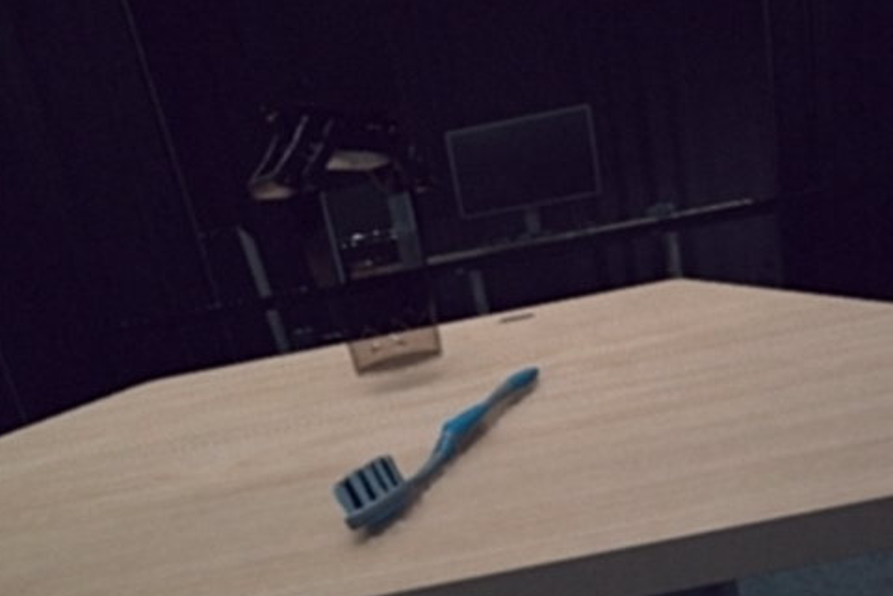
- the transparent mug how wide
Use centimeters.
- 7.1 cm
